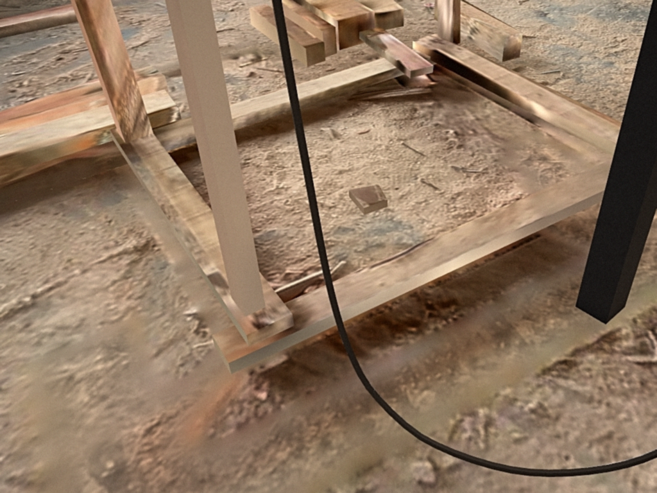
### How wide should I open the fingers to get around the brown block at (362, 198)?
4.7 centimeters.

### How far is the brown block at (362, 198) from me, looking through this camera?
100.7 centimeters.

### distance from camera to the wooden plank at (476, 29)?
140.5 centimeters.

